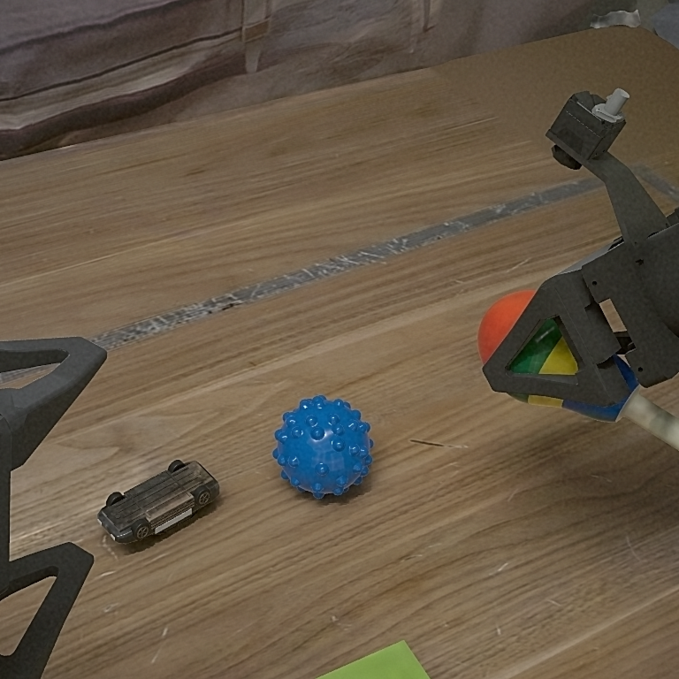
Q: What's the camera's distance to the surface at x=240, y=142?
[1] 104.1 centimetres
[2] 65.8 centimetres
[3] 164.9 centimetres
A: 1
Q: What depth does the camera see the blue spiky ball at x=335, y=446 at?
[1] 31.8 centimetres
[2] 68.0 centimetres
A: 2
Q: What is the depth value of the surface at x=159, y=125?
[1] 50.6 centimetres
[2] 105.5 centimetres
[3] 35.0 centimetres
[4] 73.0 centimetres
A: 2
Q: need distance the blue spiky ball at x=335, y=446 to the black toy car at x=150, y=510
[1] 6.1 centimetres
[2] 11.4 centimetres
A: 2
